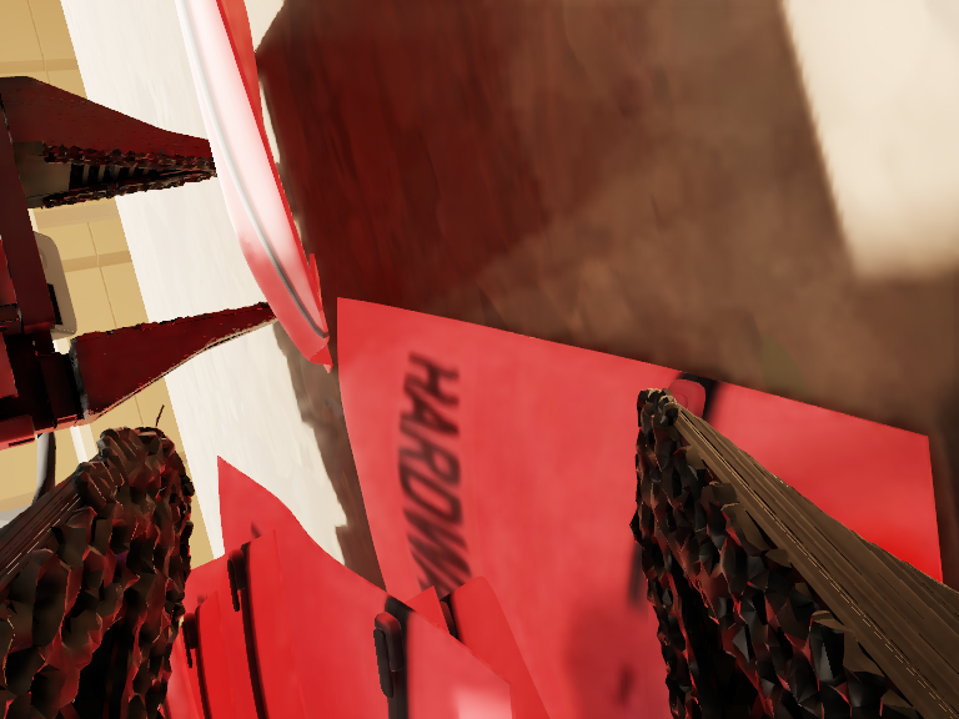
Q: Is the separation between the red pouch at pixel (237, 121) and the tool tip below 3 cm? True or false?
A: false
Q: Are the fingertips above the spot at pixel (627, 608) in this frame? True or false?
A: true
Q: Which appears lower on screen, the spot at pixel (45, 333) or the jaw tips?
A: the jaw tips
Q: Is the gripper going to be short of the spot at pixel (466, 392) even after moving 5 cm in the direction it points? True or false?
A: true
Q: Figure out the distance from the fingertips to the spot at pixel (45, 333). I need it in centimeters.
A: 21.6 cm
